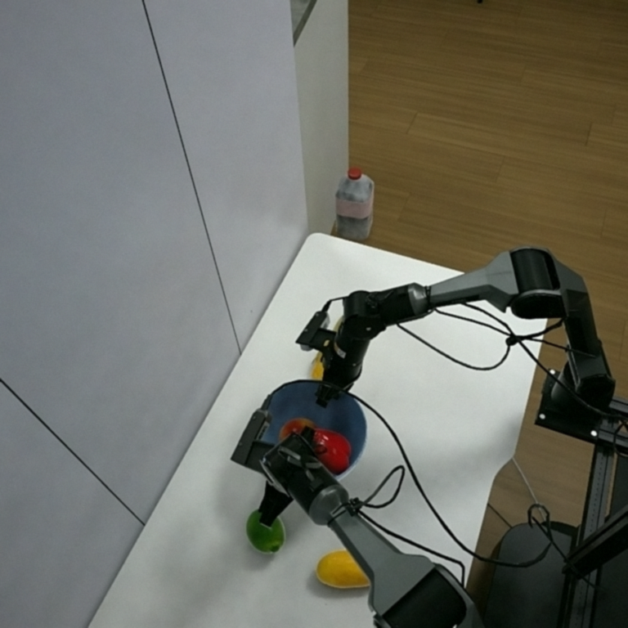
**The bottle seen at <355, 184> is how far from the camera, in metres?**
2.28m

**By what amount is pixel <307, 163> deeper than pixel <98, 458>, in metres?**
1.01m

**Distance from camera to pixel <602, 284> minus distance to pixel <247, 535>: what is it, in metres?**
1.25m

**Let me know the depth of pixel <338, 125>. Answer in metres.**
2.26m

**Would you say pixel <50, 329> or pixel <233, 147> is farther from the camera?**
Pixel <233, 147>

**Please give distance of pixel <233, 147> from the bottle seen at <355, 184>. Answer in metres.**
1.33m

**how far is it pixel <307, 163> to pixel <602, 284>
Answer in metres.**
1.26m

